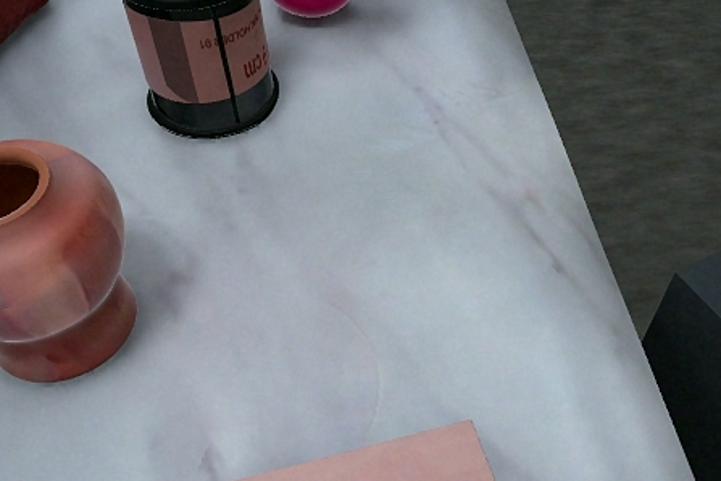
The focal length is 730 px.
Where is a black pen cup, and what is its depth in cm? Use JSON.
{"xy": [197, 71], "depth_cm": 45.4}
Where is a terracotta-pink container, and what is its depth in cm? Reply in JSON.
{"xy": [5, 221], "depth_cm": 30.1}
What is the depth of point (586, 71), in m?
1.756
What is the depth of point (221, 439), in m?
0.352
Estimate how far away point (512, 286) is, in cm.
41.8
